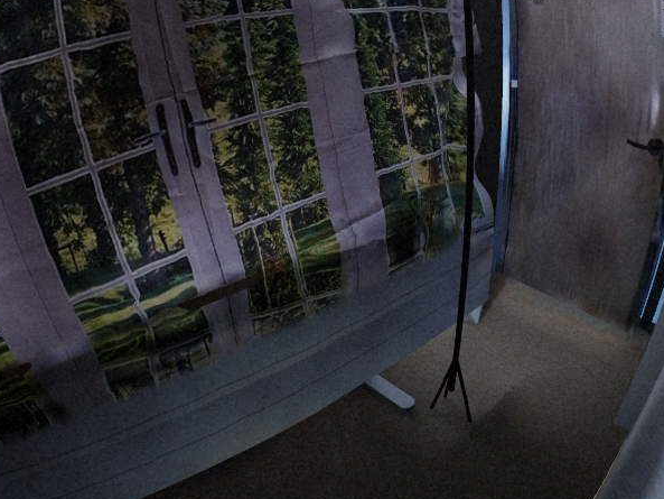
Q: Need to know the nearer one: the point at [427, 149] or the point at [653, 96].
A: point at [427, 149]
Q: Need to know the nearer one: the point at [205, 265] or the point at [343, 218].
A: point at [205, 265]
Q: Need to know the nearer one: the point at [347, 481] or the point at [308, 111].
A: point at [308, 111]
Q: Say the depth of the point at [489, 39]. Give it in centimeters. Just the number.
A: 189.5
